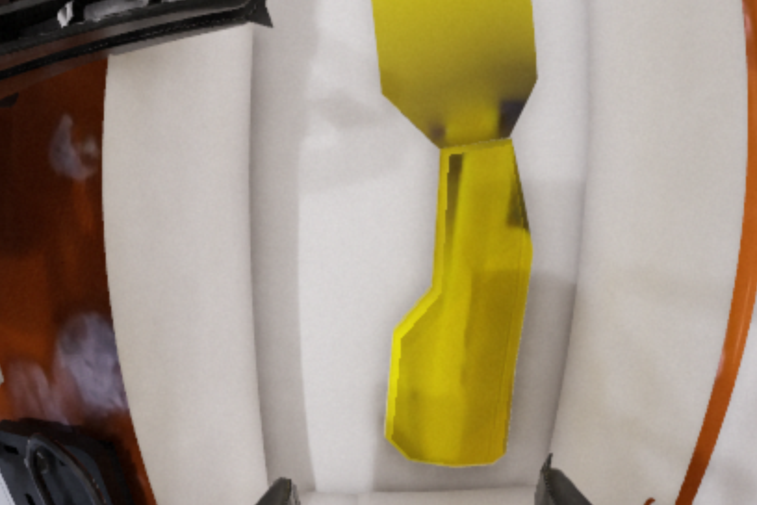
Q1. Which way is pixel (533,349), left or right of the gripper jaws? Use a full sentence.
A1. Relative to the end effector, pixel (533,349) falls on the right.

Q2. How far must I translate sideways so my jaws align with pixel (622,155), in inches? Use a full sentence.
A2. Compared with the fingertips, pixel (622,155) sits off to the side by 2.5 inches to the right.

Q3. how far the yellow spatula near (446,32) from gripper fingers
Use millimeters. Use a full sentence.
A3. The gap between the jaw tips and the yellow spatula near (446,32) is about 134 millimeters.

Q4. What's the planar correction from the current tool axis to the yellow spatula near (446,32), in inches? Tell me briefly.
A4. Move 0.3 inches to the right and 3.6 inches up.

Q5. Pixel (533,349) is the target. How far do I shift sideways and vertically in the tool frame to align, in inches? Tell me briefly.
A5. It's 1.8 inches to the right and 0.8 inches down.

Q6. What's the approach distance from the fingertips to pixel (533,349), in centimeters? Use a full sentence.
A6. The approach depth from the fingertips to pixel (533,349) is about 8.0 centimeters.

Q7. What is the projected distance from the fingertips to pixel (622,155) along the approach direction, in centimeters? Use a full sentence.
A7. Ignoring sideways offset, pixel (622,155) is ahead of the fingertips along the gripper's pointing direction by 7.4 centimeters.

